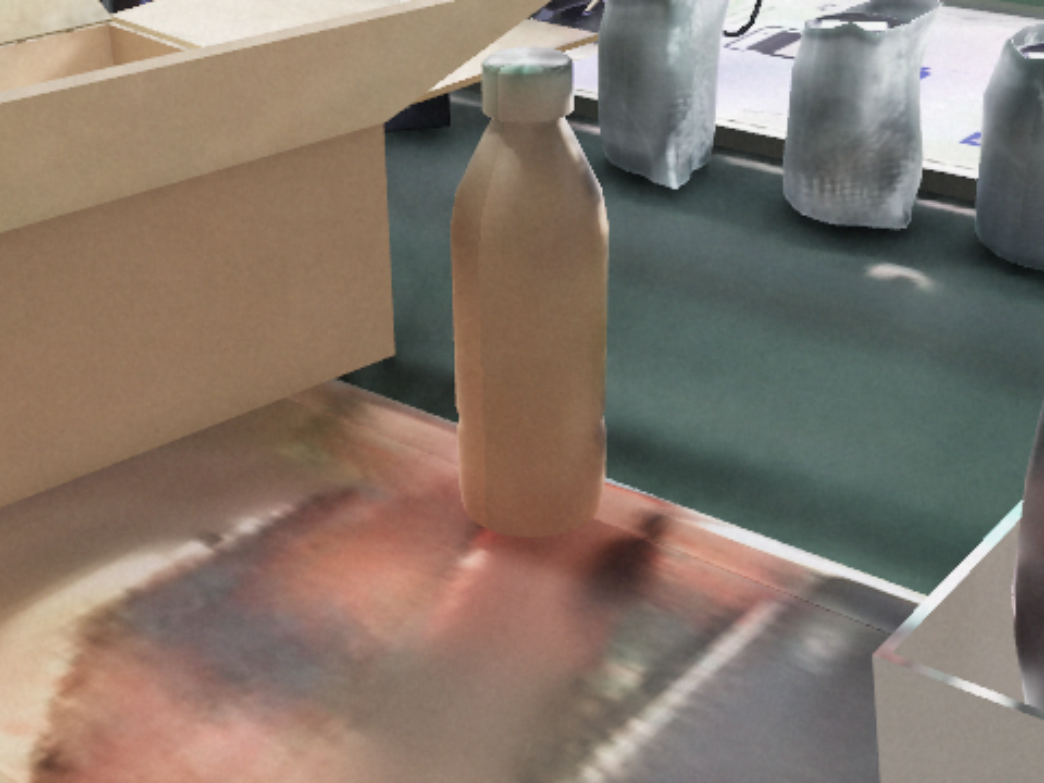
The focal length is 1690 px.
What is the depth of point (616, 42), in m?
1.186
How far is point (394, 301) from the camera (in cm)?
103.4
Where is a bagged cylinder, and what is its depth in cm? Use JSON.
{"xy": [847, 103], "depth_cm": 107.6}
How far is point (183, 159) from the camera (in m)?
0.760
